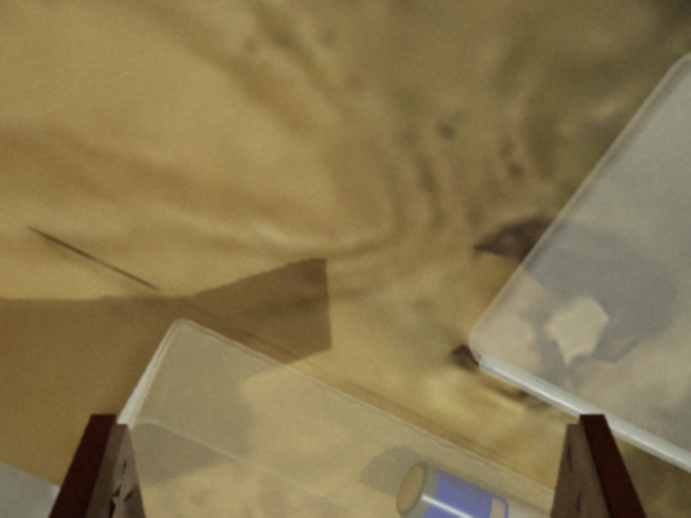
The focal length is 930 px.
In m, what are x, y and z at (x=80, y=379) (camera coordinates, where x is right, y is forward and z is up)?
(-0.062, 0.217, -0.028)

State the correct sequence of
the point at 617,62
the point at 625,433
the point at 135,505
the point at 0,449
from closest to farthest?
the point at 135,505
the point at 617,62
the point at 625,433
the point at 0,449

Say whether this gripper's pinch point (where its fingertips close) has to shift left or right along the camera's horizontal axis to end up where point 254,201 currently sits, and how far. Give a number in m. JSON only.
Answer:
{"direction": "left", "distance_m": 0.019}

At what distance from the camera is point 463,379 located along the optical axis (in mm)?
214

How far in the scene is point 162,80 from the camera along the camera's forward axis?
17.9 cm

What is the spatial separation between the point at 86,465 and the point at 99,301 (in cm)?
8.3

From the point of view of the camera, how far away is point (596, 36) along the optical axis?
0.173 m

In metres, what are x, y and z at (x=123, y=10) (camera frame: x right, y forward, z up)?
(-0.041, 0.172, 0.046)

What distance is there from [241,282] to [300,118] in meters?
0.040

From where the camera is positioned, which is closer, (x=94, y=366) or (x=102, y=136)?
(x=102, y=136)

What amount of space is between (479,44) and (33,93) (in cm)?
8.7

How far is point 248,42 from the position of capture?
0.175m

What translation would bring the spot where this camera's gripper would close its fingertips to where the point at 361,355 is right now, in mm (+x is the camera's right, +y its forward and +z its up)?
(3, 70, 11)

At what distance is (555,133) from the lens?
0.601ft

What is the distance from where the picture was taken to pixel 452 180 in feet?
0.619

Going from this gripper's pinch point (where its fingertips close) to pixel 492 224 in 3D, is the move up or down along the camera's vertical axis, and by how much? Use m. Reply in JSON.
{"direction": "up", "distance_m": 0.040}

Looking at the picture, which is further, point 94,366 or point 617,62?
point 94,366

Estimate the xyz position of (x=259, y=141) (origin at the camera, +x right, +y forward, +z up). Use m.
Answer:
(-0.017, 0.185, 0.023)

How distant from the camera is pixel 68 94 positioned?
0.181m

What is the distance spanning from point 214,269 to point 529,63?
0.258ft

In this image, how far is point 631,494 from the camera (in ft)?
0.401

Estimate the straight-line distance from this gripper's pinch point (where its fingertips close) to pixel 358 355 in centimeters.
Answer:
7.1

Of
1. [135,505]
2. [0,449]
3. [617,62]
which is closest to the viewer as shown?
[135,505]

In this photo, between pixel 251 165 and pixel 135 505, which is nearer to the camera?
pixel 135 505

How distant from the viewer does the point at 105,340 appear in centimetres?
21.1

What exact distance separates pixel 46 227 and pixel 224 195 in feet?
0.129
